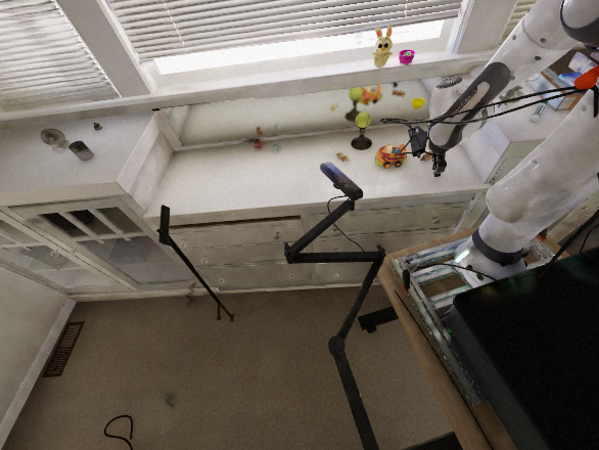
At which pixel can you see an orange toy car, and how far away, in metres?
[395,158], 1.055 metres

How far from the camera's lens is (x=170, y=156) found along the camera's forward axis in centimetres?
129.6

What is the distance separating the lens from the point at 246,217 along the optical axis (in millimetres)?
1116

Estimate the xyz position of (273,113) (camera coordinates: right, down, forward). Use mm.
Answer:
(-119, -514, 1186)

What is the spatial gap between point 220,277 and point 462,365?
1.288m

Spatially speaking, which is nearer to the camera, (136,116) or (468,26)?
(468,26)

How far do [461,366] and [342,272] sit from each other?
2.811 feet

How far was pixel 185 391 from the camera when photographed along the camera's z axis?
1.442m

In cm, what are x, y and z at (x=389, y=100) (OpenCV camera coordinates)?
(40.3, -55.2, 114.9)

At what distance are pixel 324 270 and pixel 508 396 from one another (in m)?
0.986

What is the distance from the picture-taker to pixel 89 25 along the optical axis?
2.972 ft

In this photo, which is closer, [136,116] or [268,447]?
[136,116]

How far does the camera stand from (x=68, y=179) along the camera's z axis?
0.938 m

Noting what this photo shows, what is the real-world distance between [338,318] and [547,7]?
149.0 cm

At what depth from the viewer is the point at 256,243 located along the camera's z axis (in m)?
1.280

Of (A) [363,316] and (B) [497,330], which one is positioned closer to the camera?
(B) [497,330]

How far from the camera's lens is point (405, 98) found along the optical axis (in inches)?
44.98

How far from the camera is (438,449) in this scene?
628 millimetres
